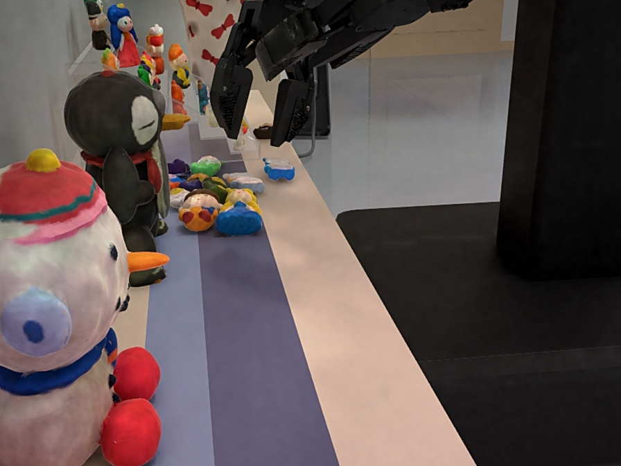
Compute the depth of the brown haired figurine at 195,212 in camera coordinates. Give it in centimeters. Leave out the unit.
74.0

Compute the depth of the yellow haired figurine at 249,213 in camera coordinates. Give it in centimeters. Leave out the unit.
73.1

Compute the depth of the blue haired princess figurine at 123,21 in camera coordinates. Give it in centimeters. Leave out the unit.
106.6

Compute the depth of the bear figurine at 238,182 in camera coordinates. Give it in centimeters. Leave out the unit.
84.2

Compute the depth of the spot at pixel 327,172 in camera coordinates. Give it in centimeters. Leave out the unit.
227.9

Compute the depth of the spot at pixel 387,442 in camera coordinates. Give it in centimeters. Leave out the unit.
43.1

